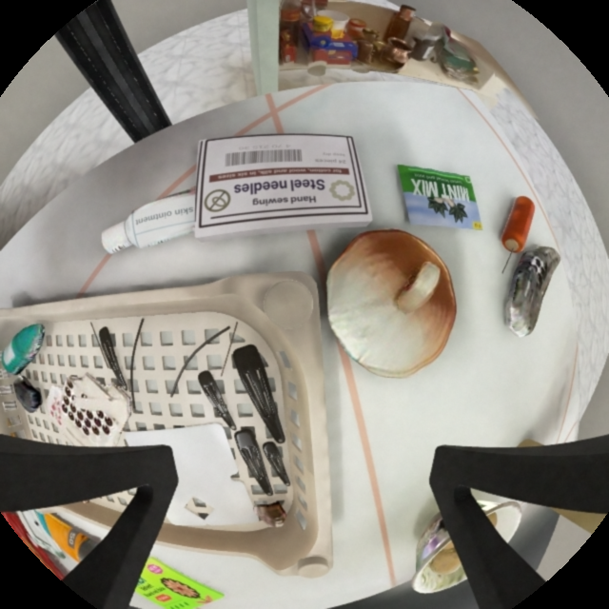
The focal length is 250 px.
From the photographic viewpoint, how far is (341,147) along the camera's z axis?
0.445ft

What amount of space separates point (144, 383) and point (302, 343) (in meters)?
0.10

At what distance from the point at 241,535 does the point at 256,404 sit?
106 millimetres

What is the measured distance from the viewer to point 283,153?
132 mm

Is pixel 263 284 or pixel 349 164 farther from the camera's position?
pixel 349 164

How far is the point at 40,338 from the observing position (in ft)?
0.35

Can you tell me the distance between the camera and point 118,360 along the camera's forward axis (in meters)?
0.12

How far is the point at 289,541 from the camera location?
10.7 centimetres

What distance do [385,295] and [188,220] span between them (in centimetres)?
11.6

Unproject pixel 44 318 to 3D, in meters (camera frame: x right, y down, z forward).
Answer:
(-0.185, 0.010, 0.112)

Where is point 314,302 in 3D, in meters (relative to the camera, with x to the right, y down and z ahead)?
(0.004, -0.001, 0.101)

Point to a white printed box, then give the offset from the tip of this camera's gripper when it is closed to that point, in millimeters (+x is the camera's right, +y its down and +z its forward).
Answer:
(318, 190), offset (8, -112, 72)

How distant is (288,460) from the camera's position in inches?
5.08

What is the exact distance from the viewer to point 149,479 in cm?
4.5

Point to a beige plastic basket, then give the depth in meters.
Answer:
(274,310), 0.093 meters

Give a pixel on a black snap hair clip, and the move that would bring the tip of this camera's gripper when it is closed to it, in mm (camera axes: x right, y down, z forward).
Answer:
(105, 340), offset (-123, -27, 62)

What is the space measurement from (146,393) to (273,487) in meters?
0.10

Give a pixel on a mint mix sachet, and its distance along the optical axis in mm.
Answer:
[455,205], 144 mm

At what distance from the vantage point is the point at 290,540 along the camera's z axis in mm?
108

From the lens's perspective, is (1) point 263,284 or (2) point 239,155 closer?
(1) point 263,284

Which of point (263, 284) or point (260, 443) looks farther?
point (260, 443)
